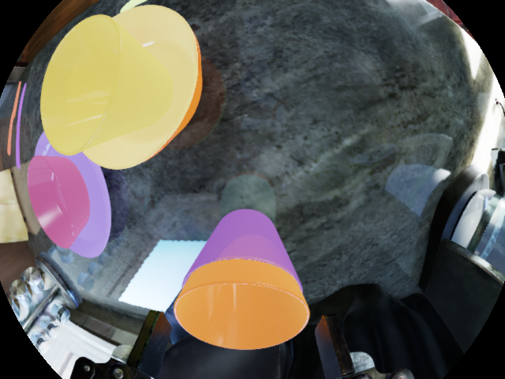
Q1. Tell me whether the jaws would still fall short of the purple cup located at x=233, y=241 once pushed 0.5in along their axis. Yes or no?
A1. Yes.

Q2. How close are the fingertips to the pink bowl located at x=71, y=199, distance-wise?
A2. ~19.5cm.

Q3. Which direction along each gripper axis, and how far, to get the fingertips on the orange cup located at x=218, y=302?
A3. 2.1cm left; 2.8cm down; 2.4cm forward.

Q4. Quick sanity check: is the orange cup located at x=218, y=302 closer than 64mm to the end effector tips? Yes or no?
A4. Yes.

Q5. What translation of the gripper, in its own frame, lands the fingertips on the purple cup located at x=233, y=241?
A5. 0.5cm left; 3.3cm up; 2.5cm forward.

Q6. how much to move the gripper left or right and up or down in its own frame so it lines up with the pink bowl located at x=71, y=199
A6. 18.2cm left; 4.4cm up.

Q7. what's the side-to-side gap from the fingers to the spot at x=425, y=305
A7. 38.4cm right.

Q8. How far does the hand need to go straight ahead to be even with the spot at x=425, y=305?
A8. ~5.2cm.

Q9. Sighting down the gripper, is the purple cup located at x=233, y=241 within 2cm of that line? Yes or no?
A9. No.

